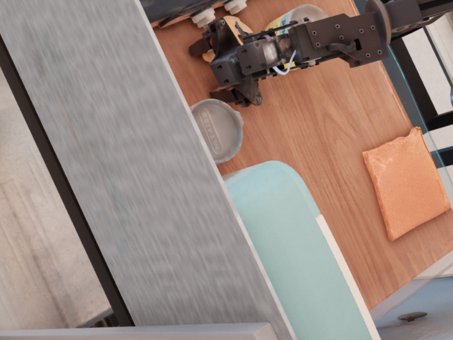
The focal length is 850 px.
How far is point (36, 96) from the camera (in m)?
0.929
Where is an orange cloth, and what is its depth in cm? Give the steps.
Location: (403, 175)
Endpoints: (388, 142), (420, 224)
Span in pixels = √((420 - 388)² + (224 - 142)²) = 88 px
Actual span ≈ 10.8 cm
Distance = focal length × actual span / span in pixels = 850 × 10.8 / 88 = 104.3 cm
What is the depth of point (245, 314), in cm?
73.8
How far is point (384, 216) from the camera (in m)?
1.026
